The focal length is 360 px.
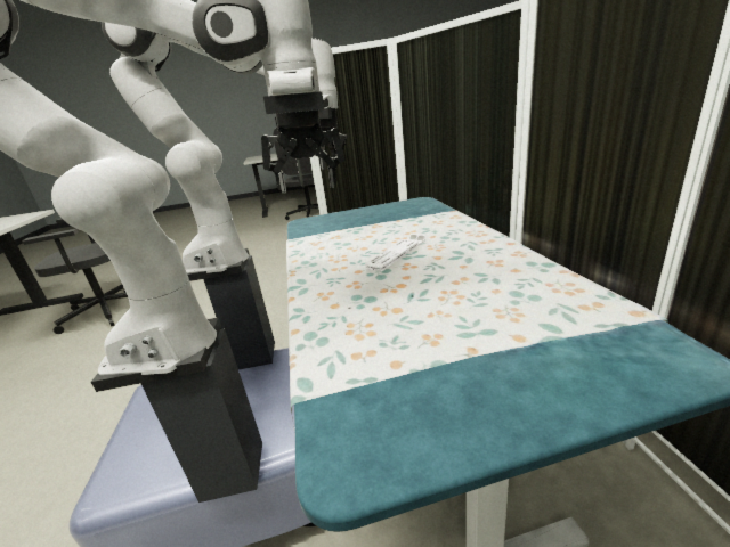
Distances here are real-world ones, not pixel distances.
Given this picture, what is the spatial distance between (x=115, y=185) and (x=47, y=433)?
1747 mm

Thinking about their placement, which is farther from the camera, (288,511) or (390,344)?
(288,511)

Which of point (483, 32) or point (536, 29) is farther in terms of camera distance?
point (483, 32)

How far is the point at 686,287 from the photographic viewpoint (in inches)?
36.78

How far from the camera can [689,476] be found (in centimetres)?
111.8

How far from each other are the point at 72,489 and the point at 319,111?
5.356 ft

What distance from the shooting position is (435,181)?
213.9 centimetres

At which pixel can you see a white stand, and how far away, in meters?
(387, 254), 1.101 meters

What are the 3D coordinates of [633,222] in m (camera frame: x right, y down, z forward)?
(0.781, -0.148, 1.038)

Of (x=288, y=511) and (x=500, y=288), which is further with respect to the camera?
(x=288, y=511)

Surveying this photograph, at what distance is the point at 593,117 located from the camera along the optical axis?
107.2 cm

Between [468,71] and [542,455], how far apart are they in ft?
5.982

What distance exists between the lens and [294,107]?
1.822 ft

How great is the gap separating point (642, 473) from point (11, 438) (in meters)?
2.541

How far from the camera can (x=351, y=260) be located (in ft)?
3.731

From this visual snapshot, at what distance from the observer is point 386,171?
2.284 m

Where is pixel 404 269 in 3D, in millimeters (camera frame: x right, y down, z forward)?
(113, -11, 1027)

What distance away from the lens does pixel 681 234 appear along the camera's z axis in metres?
0.915
